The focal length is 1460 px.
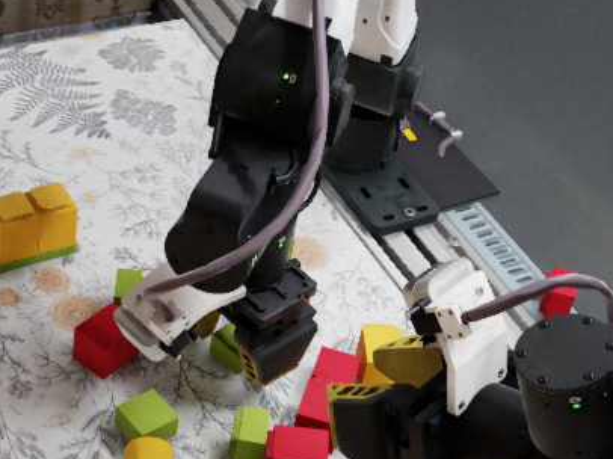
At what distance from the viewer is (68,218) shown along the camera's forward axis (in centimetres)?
114.6

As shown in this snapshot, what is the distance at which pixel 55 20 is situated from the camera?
146.1 centimetres

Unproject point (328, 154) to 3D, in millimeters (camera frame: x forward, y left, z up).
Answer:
(1290, -19, 66)

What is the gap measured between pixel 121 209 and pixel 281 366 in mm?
245

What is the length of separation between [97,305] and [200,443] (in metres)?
0.153

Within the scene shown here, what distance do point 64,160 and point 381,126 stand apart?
0.898 feet

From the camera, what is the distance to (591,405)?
75.5cm

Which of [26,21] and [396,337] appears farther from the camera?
[26,21]

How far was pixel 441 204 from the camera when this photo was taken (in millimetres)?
1288

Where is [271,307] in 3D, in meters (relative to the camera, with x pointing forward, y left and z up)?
(1.018, 0.025, -0.054)

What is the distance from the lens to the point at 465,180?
4.330 feet

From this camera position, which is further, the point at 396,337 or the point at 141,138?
the point at 141,138

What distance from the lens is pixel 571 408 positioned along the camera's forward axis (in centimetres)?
75.5

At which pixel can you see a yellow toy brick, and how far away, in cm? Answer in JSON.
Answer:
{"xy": [6, 213], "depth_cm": 111.9}

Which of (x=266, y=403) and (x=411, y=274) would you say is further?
(x=411, y=274)

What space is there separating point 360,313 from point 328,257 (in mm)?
67

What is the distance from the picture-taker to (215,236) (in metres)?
0.905

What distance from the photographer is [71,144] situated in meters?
1.277
